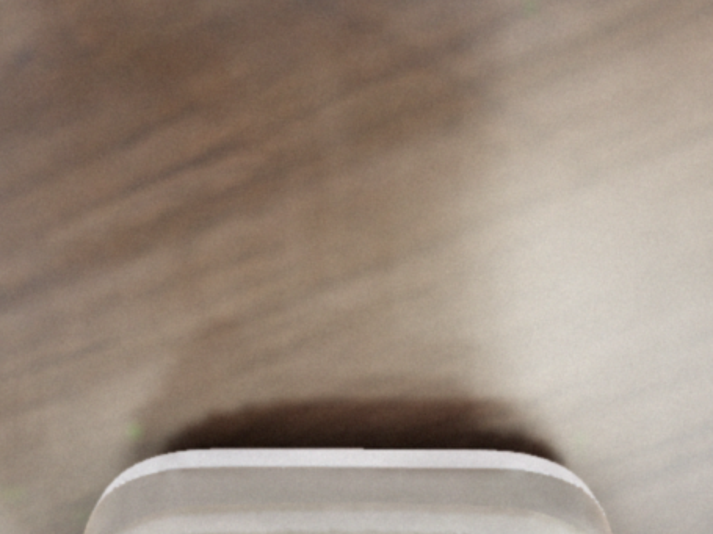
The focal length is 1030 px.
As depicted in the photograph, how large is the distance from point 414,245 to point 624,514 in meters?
0.04

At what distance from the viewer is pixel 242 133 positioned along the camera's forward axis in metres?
0.09

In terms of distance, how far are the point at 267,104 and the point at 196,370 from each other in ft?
0.09

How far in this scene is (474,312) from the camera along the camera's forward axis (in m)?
0.10

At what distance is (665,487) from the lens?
0.10 metres

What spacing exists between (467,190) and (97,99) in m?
0.03

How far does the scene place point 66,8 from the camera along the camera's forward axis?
8.7 centimetres

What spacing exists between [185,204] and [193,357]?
15 millimetres

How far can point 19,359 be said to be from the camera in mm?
98

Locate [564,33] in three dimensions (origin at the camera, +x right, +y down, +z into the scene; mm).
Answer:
(18, -20, 89)

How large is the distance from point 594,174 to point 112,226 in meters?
0.04

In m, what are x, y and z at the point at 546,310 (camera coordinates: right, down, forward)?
(0.018, 0.004, 0.098)

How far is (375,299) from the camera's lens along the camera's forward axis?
0.10 m

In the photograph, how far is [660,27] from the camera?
0.09 m

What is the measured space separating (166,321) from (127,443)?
0.046 ft

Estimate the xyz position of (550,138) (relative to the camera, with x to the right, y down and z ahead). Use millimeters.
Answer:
(17, -12, 92)

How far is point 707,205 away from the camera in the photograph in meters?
0.09

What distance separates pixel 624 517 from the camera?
10.5 cm
